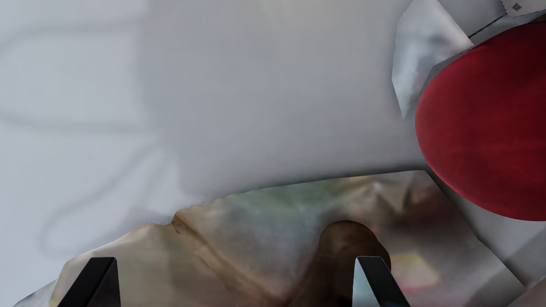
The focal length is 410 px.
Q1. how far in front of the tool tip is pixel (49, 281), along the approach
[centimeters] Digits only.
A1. 14.7

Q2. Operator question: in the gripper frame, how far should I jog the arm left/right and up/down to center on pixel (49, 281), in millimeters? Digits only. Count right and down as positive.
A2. -138, 105

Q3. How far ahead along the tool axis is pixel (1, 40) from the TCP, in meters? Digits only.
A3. 0.136

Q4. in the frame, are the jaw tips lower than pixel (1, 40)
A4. yes

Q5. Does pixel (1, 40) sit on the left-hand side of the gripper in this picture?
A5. yes

